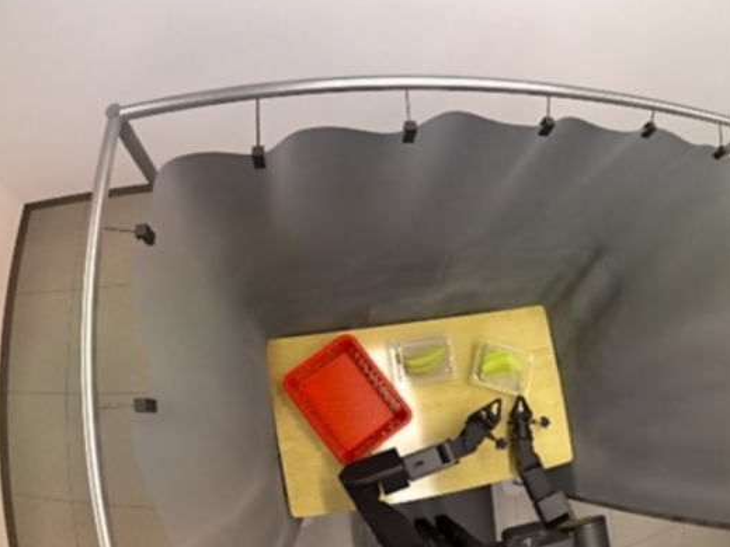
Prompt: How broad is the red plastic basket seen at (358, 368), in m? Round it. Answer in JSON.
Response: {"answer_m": 0.3}

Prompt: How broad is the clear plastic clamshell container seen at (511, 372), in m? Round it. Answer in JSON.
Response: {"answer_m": 0.2}

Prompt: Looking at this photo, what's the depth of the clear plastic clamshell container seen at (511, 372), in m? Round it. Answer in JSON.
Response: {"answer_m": 1.4}

